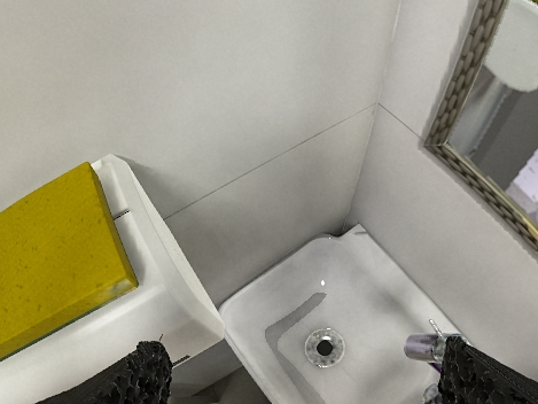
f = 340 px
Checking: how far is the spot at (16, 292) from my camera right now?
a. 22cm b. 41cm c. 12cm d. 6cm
c

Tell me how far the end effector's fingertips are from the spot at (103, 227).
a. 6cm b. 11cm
b

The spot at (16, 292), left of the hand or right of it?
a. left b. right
a

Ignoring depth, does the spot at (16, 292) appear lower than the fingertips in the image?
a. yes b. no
b

